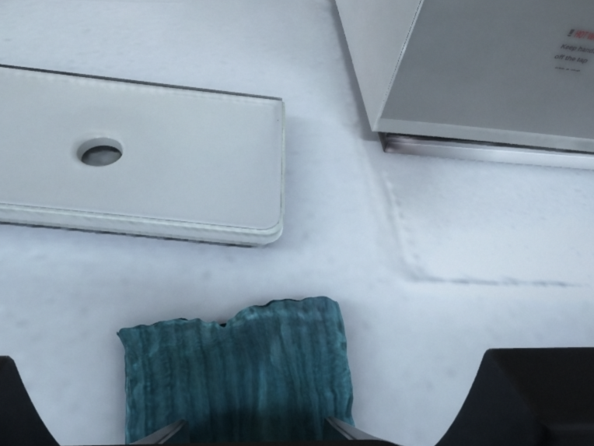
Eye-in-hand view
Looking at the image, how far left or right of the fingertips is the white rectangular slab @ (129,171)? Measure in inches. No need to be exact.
Left: 2 in.
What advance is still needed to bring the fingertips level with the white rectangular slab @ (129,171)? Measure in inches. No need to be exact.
Approximately 4 in.
